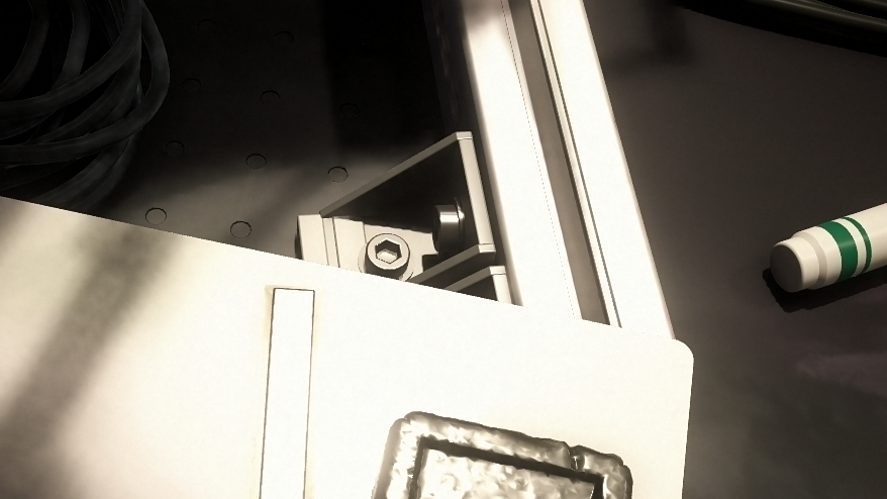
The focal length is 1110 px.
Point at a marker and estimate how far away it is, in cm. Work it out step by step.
Pixel: (843, 247)
Opposite edges: (824, 223), (843, 280)
Apparent span = √((843 − 824)² + (280 − 223)²) = 60 px
Physical span ≈ 1.9 cm
Depth = focal length × physical span / apparent span = 1110 × 1.9 / 60 = 35.1 cm
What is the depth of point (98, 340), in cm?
25.7
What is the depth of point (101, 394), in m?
0.252
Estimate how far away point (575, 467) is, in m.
0.223
